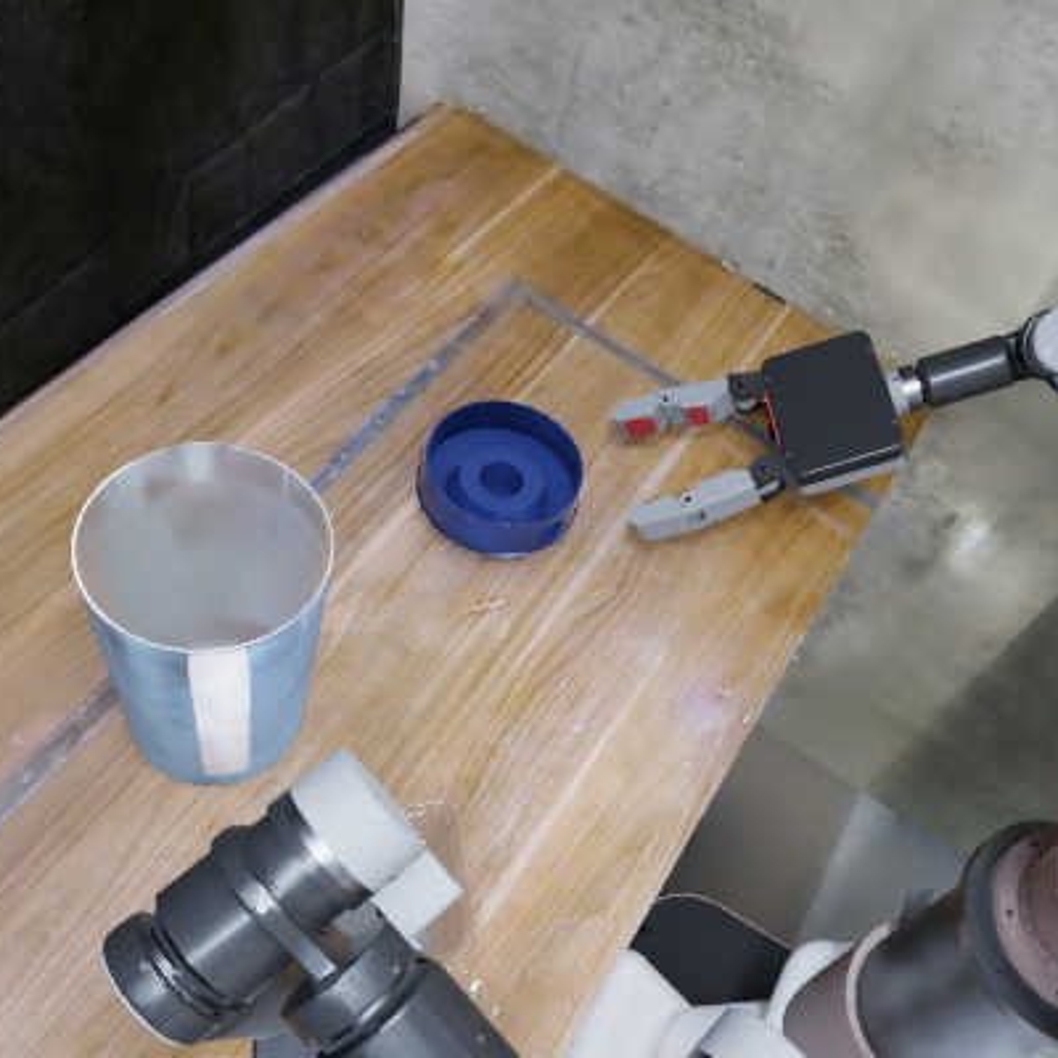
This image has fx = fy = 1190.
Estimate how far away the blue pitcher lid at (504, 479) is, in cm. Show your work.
Actual size ≈ 15.7 cm
Opposite edges: (423, 459), (579, 498)
Size in the image = √((579 − 423)² + (498 − 459)²) = 161 px
Distance from the camera = focal length × actual size / size in the image = 1190 × 15.7 / 161 = 116.0 cm
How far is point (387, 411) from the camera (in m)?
1.217
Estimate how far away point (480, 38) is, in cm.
144.8
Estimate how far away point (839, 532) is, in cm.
130.1
